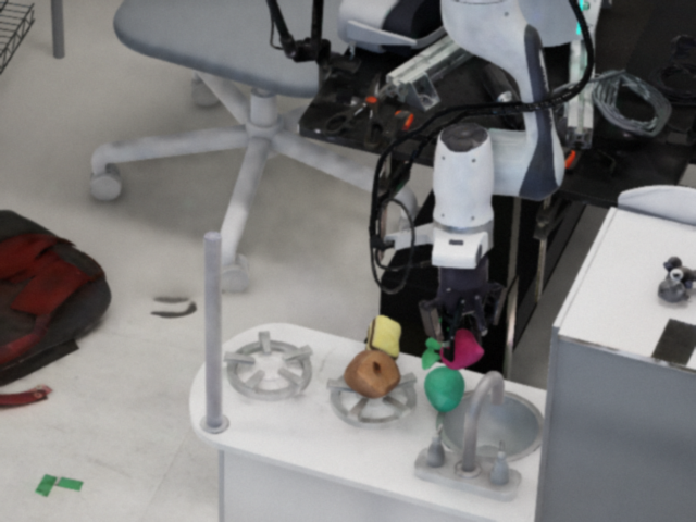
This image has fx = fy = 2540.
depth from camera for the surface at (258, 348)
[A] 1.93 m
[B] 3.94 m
B
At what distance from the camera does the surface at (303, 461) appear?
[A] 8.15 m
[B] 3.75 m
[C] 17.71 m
B
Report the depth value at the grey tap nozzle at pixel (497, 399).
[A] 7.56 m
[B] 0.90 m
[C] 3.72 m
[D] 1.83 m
C
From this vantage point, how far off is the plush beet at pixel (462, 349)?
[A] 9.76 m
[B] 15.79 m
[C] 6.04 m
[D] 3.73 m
D
